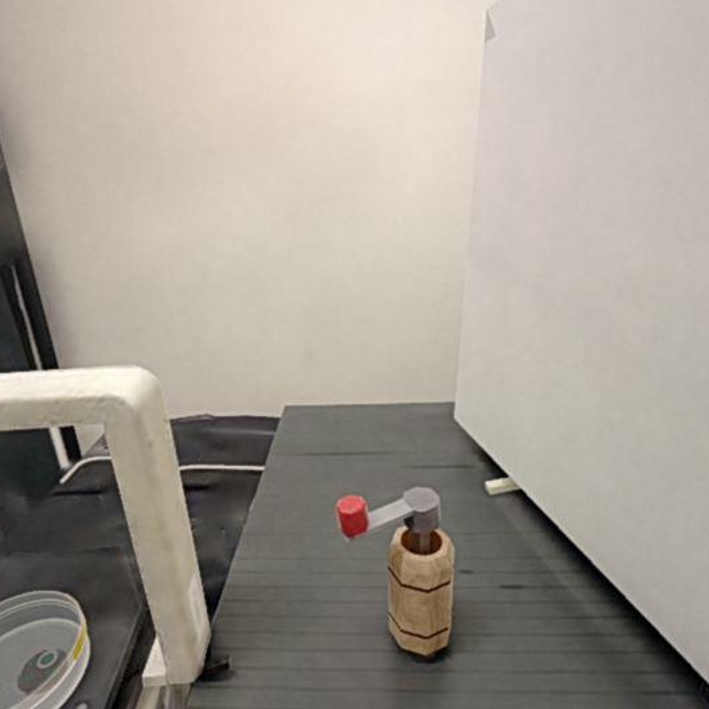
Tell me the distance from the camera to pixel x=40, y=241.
100.1 cm.

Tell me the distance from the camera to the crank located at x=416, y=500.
32.1 cm.

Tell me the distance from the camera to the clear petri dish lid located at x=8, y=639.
31.4 cm.

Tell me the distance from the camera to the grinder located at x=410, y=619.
33.5 cm.

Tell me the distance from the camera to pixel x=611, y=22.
33.0 cm.

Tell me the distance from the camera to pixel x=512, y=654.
35.6 cm.

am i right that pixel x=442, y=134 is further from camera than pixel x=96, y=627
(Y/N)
Y.

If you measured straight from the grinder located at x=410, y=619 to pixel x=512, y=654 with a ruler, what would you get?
8.9 cm.

